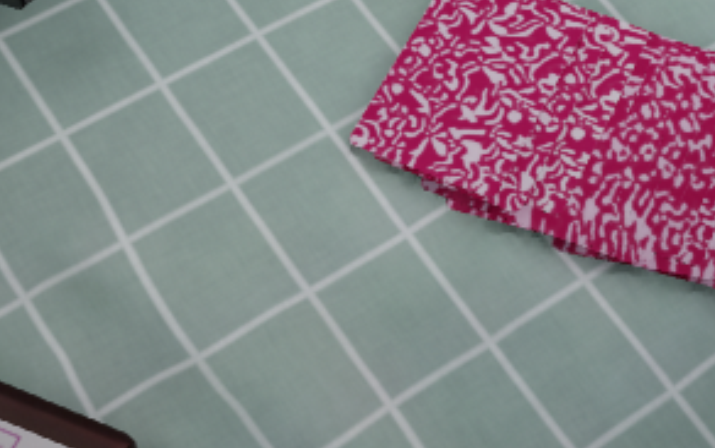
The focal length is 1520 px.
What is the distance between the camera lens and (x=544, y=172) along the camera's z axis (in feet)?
1.699

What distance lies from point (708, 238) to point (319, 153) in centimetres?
13.7

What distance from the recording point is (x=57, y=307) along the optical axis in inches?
19.71

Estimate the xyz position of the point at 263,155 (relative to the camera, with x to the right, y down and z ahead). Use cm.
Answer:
(-3.2, -2.4, 52.8)

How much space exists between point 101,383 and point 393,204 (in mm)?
112

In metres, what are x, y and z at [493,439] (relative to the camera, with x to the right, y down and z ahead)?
(0.043, 0.068, 0.479)

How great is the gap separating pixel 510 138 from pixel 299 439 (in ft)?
0.414

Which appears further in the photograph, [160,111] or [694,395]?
[160,111]

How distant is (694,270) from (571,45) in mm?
96

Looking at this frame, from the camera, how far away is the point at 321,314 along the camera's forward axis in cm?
50.0

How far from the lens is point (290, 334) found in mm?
496

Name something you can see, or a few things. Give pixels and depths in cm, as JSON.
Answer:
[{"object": "pink patterned rectangle", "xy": [456, 64], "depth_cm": 53.8}]

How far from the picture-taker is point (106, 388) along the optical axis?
1.599ft

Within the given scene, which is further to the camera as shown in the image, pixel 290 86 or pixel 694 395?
pixel 290 86

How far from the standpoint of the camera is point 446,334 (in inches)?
19.56

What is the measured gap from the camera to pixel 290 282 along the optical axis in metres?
0.506

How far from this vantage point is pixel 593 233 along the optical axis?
0.506 meters
